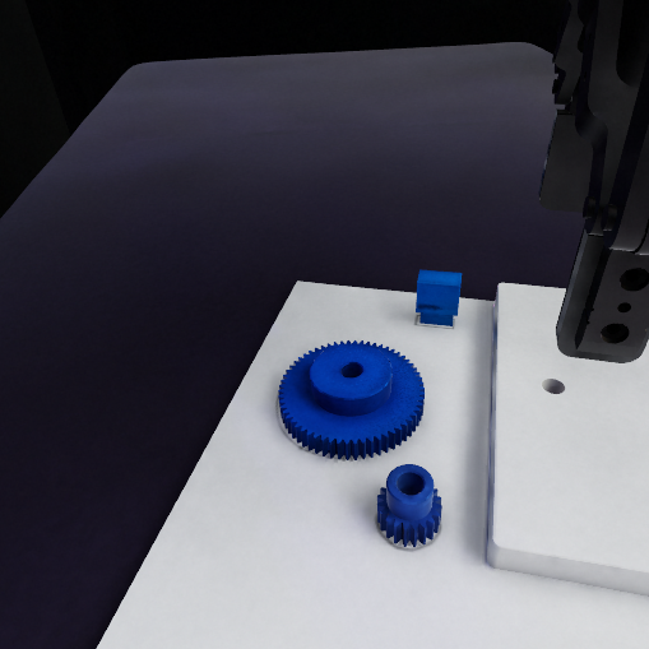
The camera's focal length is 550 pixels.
1. In this picture, how far from the camera is the blue rectangular plug at x=436, y=296? Give it in cm.
26.7
2. How far apart are the blue rectangular plug at x=436, y=296 and the small blue gear at x=408, y=483 in real space, point to point? Give it in cm.
10.8
3. Judge whether the point at x=284, y=98 lies more than 100 cm away from the camera. Reply YES or NO.
NO
4. Between the point at x=348, y=200 and the point at x=233, y=97, what's the distance? Give it in cm.
32.1
